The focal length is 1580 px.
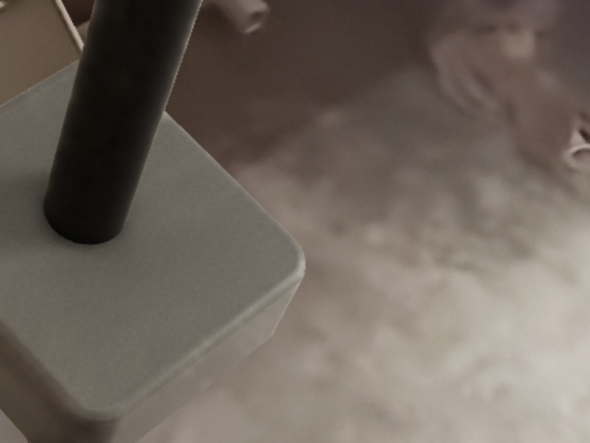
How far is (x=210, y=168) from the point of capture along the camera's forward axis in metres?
2.483

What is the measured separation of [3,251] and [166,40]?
0.500 meters

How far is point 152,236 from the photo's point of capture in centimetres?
238.3

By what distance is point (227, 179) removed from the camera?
248.1cm

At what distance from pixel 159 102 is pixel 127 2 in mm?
210

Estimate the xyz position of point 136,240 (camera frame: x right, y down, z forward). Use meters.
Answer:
(-0.237, 0.029, 2.371)

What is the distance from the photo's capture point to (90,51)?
2.033 metres

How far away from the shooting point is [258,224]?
2449 millimetres

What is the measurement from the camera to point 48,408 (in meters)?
2.242

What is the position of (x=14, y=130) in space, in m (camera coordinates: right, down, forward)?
(-0.433, -0.141, 2.420)

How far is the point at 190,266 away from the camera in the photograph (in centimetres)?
237.3

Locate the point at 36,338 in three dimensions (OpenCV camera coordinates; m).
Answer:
(-0.367, 0.166, 2.233)

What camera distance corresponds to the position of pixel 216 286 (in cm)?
236.6

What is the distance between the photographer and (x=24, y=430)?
7.686ft
